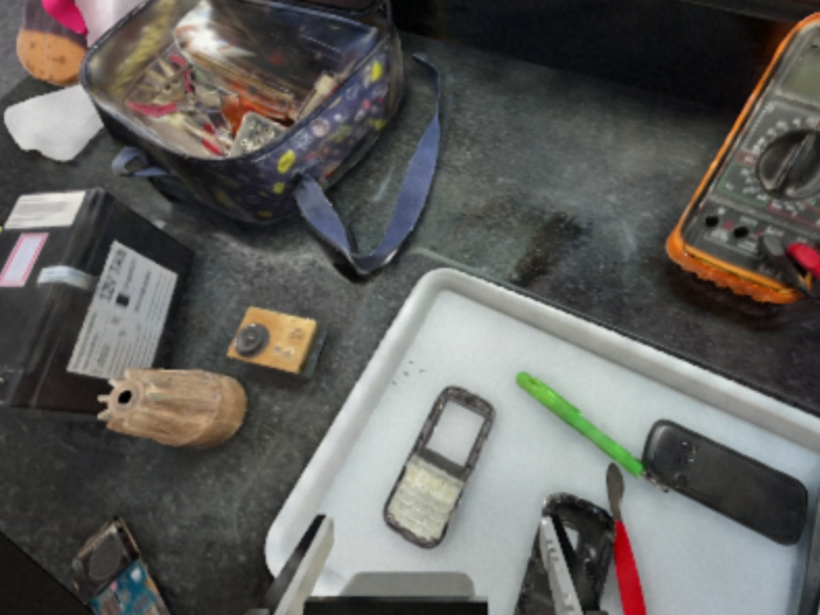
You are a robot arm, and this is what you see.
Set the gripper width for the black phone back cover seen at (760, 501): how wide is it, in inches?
It measures about 1.6in.
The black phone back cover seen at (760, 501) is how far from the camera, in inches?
I'd say 9.7in.
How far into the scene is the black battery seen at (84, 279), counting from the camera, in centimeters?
It's roughly 26.6cm from the lens.
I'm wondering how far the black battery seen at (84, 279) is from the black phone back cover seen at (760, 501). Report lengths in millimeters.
Looks like 465mm.
